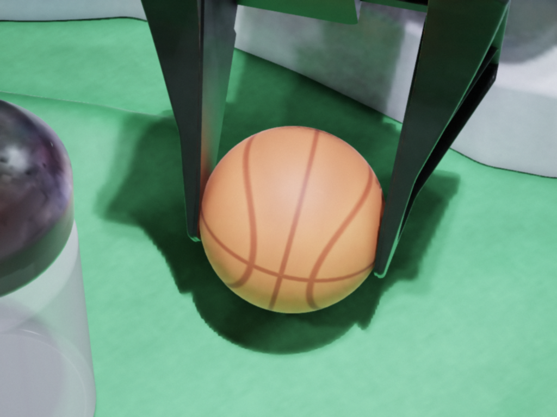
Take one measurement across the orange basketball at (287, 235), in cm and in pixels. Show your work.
Physical size ≈ 5.8 cm
Opposite edges: (274, 311), (306, 127)
Apparent size = √((306 - 274)² + (311 - 127)²) = 187 px
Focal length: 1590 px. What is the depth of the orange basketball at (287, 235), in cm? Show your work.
Depth = focal length · physical size / apparent size = 1590 · 5.8 / 187 = 49.3 cm
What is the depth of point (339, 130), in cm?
58.5
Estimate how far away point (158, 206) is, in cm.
55.4
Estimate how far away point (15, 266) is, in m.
0.40
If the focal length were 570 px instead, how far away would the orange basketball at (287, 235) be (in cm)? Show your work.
Depth = focal length · physical size / apparent size = 570 · 5.8 / 187 = 17.7 cm
